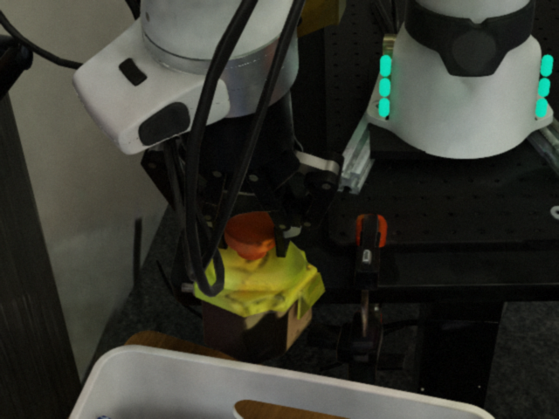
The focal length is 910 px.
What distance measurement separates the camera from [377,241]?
807 millimetres

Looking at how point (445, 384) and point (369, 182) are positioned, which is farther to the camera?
point (445, 384)

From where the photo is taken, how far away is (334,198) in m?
0.879

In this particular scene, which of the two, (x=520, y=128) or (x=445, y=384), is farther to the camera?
(x=445, y=384)

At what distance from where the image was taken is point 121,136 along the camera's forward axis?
0.499m

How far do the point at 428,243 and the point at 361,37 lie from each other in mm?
384

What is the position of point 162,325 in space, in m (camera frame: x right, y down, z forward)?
(-0.236, 0.233, 1.839)

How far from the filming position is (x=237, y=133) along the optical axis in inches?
21.52

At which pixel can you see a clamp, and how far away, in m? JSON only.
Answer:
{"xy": [353, 348], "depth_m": 0.809}

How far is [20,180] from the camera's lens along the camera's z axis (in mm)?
970

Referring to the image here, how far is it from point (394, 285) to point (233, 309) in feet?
0.609

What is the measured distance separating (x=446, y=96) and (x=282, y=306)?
0.294 meters

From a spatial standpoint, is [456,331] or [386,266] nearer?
[386,266]

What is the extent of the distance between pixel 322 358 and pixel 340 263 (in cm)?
96.6

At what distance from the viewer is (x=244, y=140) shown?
0.553m

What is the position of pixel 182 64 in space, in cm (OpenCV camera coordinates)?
(-5.3, -7.9, 49.9)

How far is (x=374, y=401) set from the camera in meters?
0.636

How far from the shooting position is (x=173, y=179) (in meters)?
0.552
